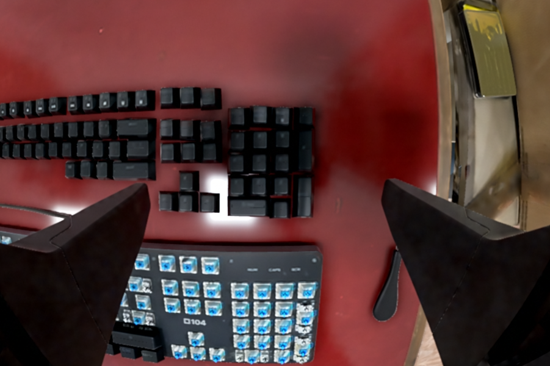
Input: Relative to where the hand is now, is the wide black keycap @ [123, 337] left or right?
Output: left
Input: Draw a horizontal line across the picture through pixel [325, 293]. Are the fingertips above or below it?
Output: above
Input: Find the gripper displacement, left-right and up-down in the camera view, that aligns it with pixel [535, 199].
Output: right: 13.0 inches / down: 3.5 inches
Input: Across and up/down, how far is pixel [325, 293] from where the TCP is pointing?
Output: right: 2.6 inches / down: 6.5 inches
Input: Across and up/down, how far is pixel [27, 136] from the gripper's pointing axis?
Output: left: 9.3 inches / down: 1.2 inches
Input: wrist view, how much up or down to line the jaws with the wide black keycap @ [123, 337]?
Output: down: 7.9 inches
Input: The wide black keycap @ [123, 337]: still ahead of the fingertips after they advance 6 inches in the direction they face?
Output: no
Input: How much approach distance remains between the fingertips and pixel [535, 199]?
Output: about 4.8 inches
